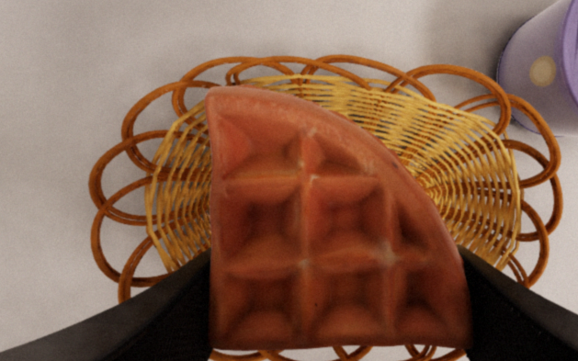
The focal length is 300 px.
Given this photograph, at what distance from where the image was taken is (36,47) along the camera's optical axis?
0.568 ft

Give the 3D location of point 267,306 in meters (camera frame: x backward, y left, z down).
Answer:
(-0.101, 0.004, 0.039)

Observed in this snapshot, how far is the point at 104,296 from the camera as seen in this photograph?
18.9cm

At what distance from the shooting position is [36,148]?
0.182 metres

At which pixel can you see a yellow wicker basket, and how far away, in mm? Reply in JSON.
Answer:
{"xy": [373, 112], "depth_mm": 130}

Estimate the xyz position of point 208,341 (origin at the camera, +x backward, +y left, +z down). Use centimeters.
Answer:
(-10.1, 2.2, 4.8)

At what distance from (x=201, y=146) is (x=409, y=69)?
0.357 ft

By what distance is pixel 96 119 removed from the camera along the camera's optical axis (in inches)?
6.87

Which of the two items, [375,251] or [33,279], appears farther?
[33,279]

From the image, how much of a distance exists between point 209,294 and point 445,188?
121 mm

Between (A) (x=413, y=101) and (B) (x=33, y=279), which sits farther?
(B) (x=33, y=279)

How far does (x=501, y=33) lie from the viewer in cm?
13.5

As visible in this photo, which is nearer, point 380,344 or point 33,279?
point 380,344

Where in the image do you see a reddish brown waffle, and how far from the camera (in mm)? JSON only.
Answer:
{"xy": [351, 213], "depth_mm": 94}

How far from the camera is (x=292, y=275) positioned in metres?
0.092

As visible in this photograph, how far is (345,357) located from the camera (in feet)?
0.404

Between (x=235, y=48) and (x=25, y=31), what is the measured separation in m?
0.106

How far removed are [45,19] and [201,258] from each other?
0.157 metres

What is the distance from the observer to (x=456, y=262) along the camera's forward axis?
8.2cm
